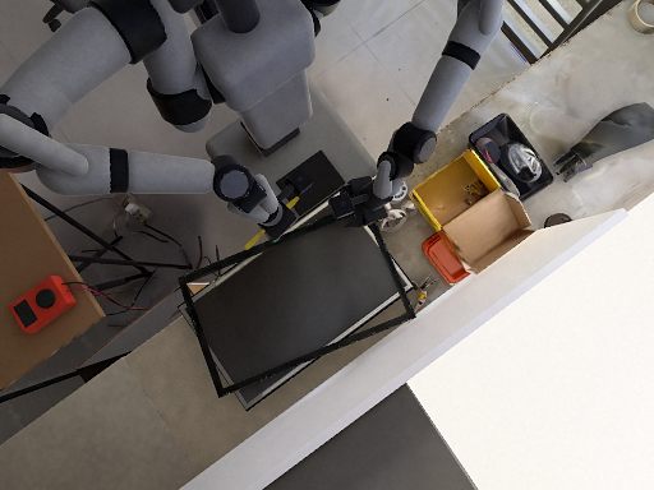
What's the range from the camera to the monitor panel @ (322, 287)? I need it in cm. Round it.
90 cm.
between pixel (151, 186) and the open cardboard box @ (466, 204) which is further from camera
The open cardboard box @ (466, 204).
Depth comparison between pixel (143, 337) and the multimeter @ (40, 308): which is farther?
Pixel (143, 337).
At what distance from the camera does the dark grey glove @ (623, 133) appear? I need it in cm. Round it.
94 cm.
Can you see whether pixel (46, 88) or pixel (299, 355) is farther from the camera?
Pixel (299, 355).
